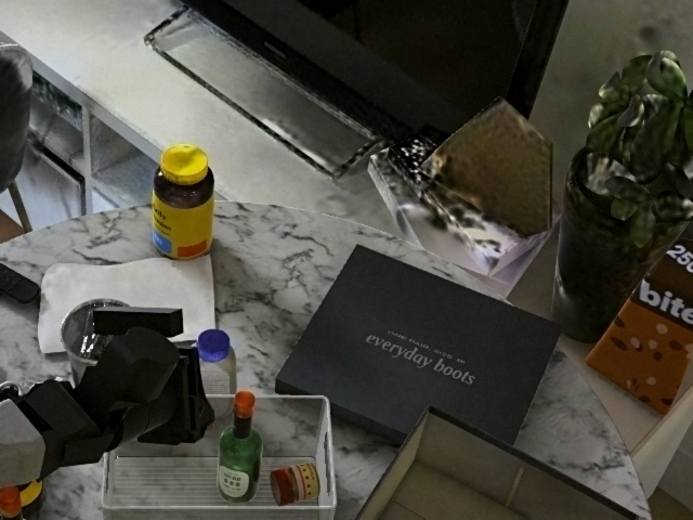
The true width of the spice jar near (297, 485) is 0.04 m.
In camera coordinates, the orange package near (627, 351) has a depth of 1.87 m.
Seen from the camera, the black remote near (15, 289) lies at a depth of 1.74 m.
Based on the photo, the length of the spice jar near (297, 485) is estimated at 0.06 m.
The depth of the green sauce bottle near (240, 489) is 1.54 m.
